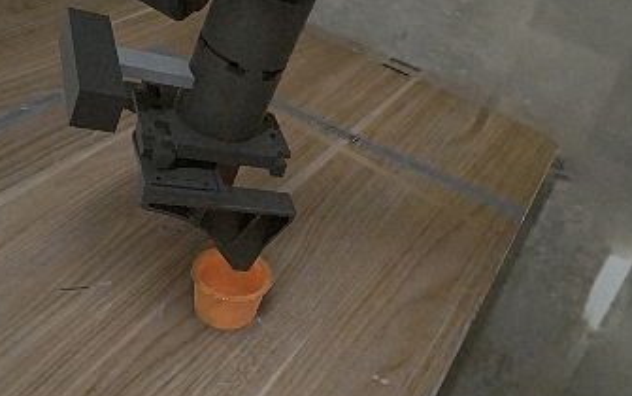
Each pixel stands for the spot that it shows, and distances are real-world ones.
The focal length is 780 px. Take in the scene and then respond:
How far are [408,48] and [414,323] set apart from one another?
50.9 centimetres

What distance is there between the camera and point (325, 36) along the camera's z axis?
111.5 cm

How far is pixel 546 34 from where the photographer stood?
0.970 m

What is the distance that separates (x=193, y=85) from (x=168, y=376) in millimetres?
214

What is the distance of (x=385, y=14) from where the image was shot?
3.472ft

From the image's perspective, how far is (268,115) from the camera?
1.792ft

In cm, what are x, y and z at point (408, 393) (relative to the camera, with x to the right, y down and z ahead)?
(7.2, 15.0, 60.2)

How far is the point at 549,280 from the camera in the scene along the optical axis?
1118mm

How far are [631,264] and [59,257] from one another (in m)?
0.760

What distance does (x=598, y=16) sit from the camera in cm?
93.1

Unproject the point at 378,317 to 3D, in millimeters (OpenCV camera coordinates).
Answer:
(54, 101, 663)

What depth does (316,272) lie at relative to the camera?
69.4 cm

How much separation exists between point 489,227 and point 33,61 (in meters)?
0.530

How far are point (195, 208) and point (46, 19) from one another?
58.0 cm

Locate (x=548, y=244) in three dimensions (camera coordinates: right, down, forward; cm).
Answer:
(33.2, 6.6, 109.5)

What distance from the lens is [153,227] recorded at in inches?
27.42

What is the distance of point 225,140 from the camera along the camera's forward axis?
499mm

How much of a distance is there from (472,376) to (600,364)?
0.687ft
